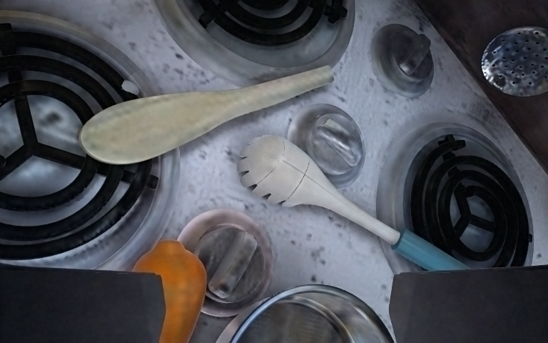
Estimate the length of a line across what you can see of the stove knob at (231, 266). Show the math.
Physical size ≈ 3.6 cm
Edge pixels: (221, 228), (241, 300)
Size in the image = √((241 − 221)² + (300 − 228)²) = 75 px
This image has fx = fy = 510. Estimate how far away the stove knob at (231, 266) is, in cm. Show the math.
Depth = focal length × physical size ÷ size in the image = 510 × 3.6 ÷ 75 = 24.5 cm
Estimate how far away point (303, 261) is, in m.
0.28
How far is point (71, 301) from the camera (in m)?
0.07
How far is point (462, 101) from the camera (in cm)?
37.4
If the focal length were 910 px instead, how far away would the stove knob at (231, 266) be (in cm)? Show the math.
Depth = focal length × physical size ÷ size in the image = 910 × 3.6 ÷ 75 = 43.7 cm
